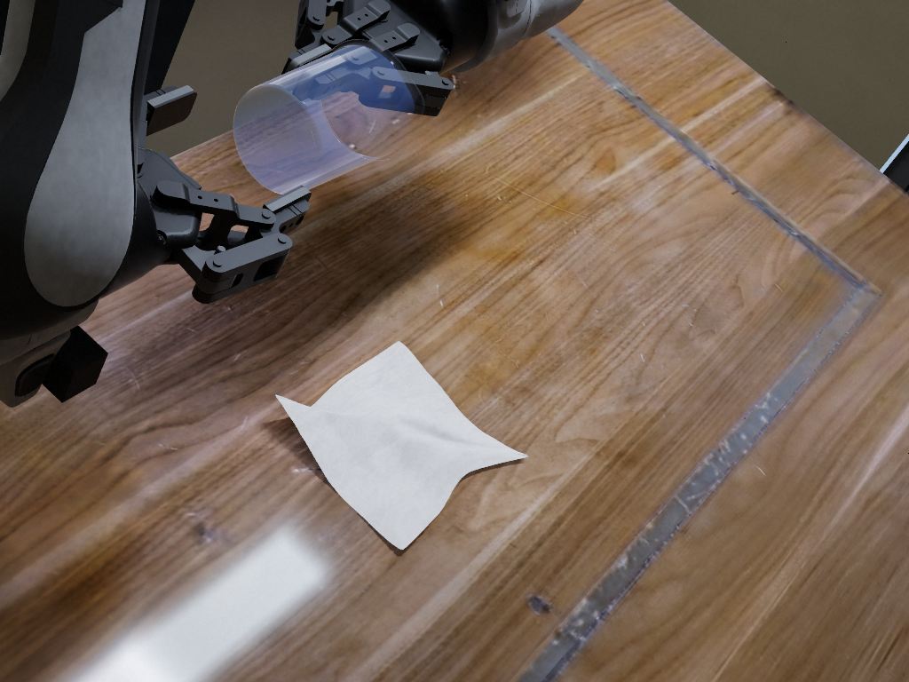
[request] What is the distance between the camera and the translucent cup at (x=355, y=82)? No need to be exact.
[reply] 96 centimeters.
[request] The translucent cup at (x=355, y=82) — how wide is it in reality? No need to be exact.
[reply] 7 centimeters.
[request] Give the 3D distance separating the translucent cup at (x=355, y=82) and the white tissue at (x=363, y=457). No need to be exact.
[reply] 28 centimeters.
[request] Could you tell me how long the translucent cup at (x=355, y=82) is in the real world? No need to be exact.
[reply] 12 centimeters.
